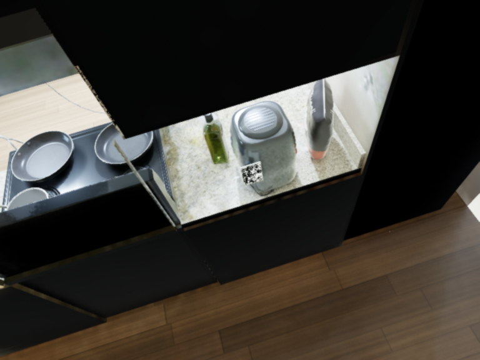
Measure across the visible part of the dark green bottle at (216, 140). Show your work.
Actual size ≈ 8.7 cm
Edge pixels: (206, 143), (225, 138)
Apparent size = √((225 - 206)² + (143 - 138)²) = 20 px
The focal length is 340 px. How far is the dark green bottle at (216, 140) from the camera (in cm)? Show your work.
Depth = focal length × actual size / apparent size = 340 × 8.7 / 20 = 147.9 cm
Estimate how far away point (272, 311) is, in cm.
204.6
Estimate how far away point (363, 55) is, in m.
0.911
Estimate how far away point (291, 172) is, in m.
1.387
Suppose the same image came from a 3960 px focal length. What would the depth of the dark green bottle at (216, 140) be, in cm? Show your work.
Depth = focal length × actual size / apparent size = 3960 × 8.7 / 20 = 1722.6 cm
